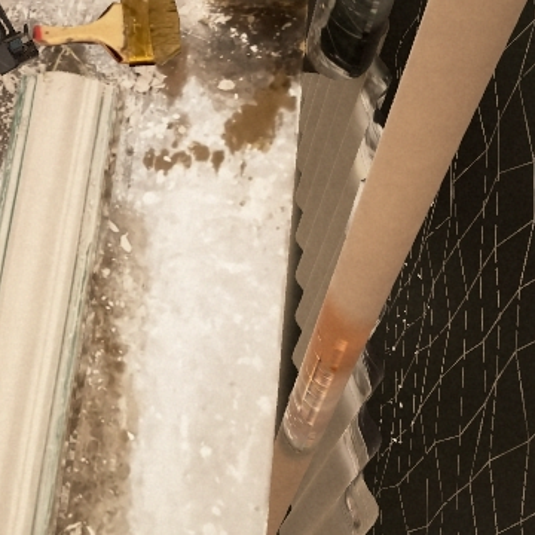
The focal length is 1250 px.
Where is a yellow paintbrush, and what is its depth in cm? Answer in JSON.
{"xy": [143, 34], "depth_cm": 157.5}
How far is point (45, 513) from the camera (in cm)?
135.4
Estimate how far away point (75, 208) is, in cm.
148.1
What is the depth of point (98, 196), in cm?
149.5
